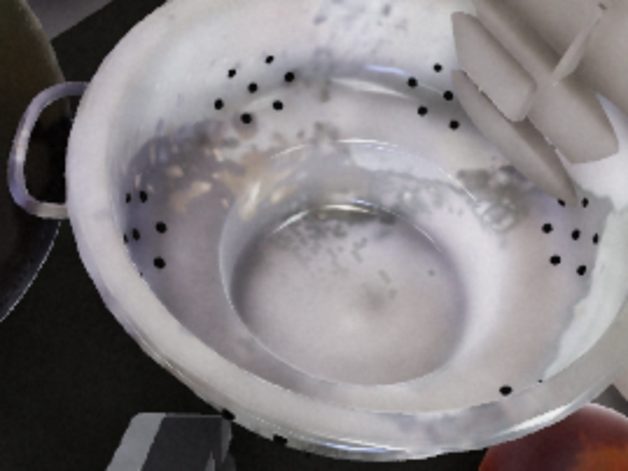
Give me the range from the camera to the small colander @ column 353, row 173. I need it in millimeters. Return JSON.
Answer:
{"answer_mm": 205}
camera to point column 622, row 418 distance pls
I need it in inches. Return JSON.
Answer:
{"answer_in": 6.7}
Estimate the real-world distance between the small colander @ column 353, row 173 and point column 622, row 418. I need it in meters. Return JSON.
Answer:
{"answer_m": 0.075}
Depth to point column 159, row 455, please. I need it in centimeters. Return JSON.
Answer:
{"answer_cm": 15.1}
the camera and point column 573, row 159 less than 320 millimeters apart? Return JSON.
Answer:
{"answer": true}
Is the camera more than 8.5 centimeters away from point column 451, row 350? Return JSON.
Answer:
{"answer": true}
